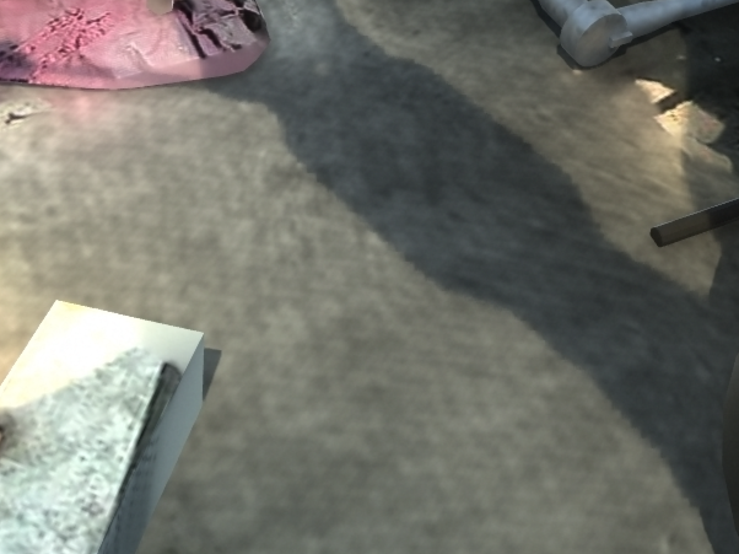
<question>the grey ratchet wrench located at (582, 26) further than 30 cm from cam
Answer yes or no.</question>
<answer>Yes.</answer>
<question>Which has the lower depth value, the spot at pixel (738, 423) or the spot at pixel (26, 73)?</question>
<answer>spot at pixel (738, 423)</answer>
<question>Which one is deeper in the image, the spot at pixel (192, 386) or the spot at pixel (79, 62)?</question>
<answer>spot at pixel (79, 62)</answer>
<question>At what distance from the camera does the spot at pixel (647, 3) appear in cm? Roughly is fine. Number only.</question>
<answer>75</answer>
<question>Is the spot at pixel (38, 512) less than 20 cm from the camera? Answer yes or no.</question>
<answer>No.</answer>
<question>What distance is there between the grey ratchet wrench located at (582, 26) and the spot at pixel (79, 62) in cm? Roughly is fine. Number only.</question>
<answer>30</answer>
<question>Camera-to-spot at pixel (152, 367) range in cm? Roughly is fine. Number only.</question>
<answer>51</answer>
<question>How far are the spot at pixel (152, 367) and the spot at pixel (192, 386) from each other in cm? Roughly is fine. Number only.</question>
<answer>3</answer>
